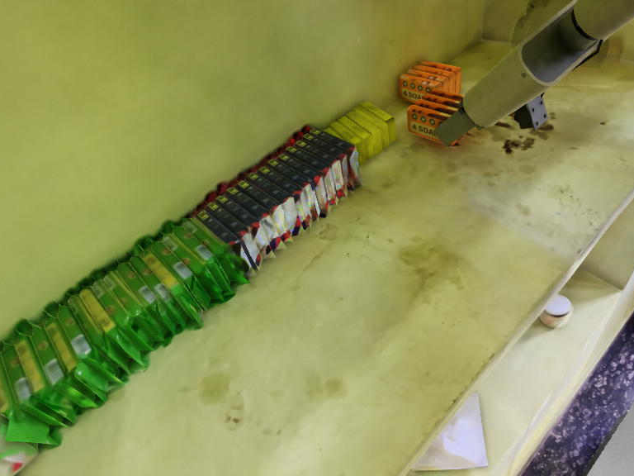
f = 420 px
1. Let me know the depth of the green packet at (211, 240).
Roughly 18.1in.
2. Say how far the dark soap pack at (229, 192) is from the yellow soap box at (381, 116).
Roughly 9.4in.
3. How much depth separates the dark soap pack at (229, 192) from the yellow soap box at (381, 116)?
Roughly 3.1in.
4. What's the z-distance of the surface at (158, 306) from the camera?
Roughly 16.6in.
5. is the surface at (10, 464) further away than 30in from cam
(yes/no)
No.
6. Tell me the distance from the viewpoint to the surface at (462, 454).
Roughly 28.2in.
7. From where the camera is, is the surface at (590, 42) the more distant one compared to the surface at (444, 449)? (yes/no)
No.
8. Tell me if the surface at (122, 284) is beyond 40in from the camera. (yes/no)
No.
